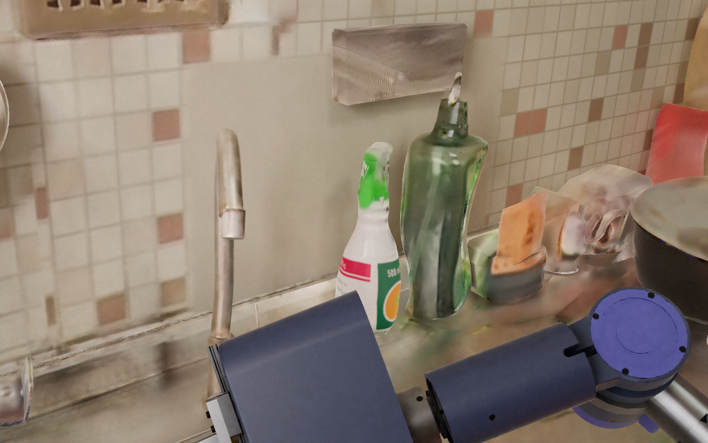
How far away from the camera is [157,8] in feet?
2.38

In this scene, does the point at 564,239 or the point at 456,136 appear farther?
the point at 564,239

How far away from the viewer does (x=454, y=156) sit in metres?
0.89

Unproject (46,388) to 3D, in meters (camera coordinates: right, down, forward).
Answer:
(-0.290, 0.158, 0.779)

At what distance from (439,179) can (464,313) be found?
0.615 feet

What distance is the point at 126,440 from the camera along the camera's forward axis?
2.452ft

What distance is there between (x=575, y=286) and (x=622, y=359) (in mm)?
651

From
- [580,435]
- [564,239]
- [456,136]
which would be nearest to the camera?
[580,435]

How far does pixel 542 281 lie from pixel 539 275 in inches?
0.60

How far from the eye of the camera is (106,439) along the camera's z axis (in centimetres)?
74.8

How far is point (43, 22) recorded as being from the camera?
668 millimetres

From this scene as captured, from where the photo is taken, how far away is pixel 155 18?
0.73 metres

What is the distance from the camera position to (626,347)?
46.1 centimetres

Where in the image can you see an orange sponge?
(507, 260)

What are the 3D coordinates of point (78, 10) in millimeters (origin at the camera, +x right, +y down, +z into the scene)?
(-228, -174, 683)

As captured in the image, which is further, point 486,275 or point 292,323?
point 486,275

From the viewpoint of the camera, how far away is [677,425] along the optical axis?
0.47 metres

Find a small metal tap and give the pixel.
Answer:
(229,226)

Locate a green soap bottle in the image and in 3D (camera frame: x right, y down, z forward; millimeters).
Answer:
(428, 211), at (84, -11, 936)

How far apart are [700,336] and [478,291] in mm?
265
